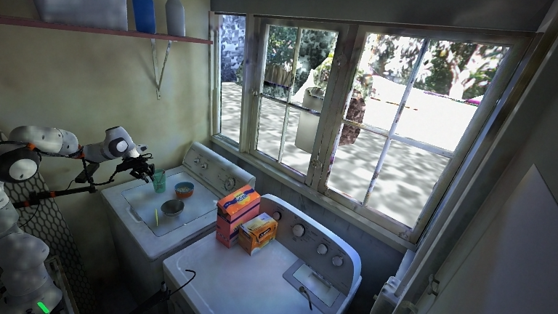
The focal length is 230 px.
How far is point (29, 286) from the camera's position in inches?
34.03

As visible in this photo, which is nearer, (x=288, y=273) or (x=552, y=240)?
(x=552, y=240)

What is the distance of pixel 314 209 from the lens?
1.464m

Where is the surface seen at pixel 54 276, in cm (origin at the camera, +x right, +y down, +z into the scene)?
(-107.3, 57.0, 108.9)

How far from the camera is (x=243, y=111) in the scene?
1.633 metres

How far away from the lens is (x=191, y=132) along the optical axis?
72.69 inches

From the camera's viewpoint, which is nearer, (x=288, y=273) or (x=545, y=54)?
(x=545, y=54)

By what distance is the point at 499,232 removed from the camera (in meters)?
0.297

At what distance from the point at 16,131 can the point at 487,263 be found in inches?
48.94

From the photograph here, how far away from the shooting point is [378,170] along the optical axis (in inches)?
45.58

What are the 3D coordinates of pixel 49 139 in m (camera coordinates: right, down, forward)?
(-0.816, -0.061, 0.810)

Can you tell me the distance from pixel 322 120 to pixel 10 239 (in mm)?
1367

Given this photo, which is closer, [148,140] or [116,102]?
[116,102]

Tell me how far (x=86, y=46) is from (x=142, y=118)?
1.539 ft

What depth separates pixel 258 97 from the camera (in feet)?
5.137

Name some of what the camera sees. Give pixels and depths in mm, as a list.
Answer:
- steel bowl (175,205): 1362 mm
- green plastic cup (159,187): 1454 mm
- orange detergent box (242,213): 1157 mm

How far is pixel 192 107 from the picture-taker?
1.765m

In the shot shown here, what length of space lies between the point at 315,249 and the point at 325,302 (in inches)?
8.92
